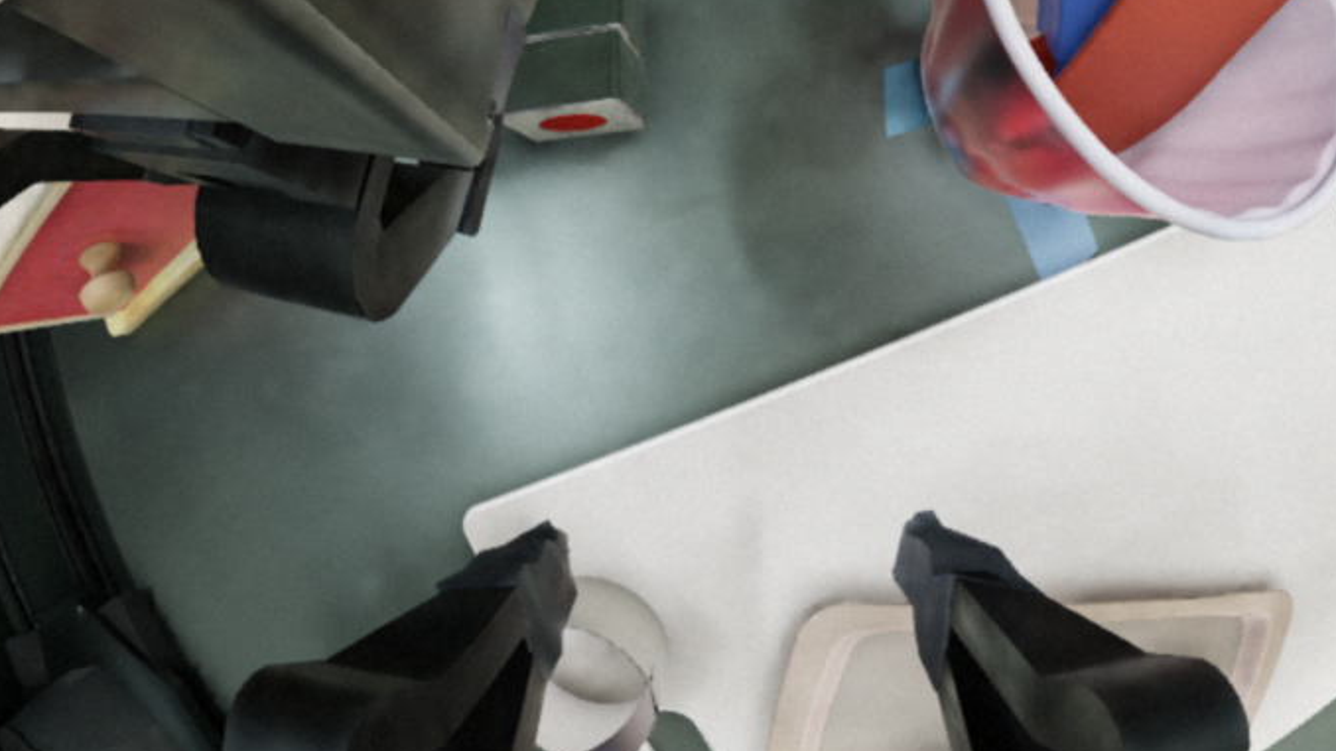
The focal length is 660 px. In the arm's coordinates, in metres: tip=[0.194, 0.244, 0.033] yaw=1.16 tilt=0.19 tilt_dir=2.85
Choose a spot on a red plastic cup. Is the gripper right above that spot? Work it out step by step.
Red plastic cup: at (1238, 138)
Where the gripper would land: (746, 443)
Error right in the image ≈ 0.125 m
Error up in the image ≈ 0.091 m
Image right, in the arm's axes = (cos(yaw), sin(yaw)) = (cos(1.16), sin(1.16)) = (0.399, 0.917)
Image up, in the arm's axes = (-sin(yaw), cos(yaw)) = (-0.917, 0.399)
Move = error right * image right + error up * image up = 0.125 * (0.399, 0.917) + 0.091 * (-0.917, 0.399) = (-0.034, 0.151) m
New position = tip + move = (0.194, 0.244) + (-0.034, 0.151) = (0.160, 0.395) m
Length of the move = sqrt((-0.034)^2 + 0.151^2) = 0.155 m
Lined up (within 0.02 m)? 0.155 >= 0.02, so no
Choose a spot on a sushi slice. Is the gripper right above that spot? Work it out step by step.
Sushi slice: at (607, 71)
Where the gripper would land: (746, 443)
Error right in the image ≈ -0.036 m
Error up in the image ≈ 0.107 m
Image right, in the arm's axes = (cos(yaw), sin(yaw)) = (cos(1.16), sin(1.16)) = (0.399, 0.917)
Image up, in the arm's axes = (-sin(yaw), cos(yaw)) = (-0.917, 0.399)
Move = error right * image right + error up * image up = -0.036 * (0.399, 0.917) + 0.107 * (-0.917, 0.399) = (-0.112, 0.010) m
New position = tip + move = (0.194, 0.244) + (-0.112, 0.010) = (0.082, 0.254) m
Length of the move = sqrt((-0.112)^2 + 0.010^2) = 0.112 m
Lined up (within 0.02 m)? 0.112 >= 0.02, so no
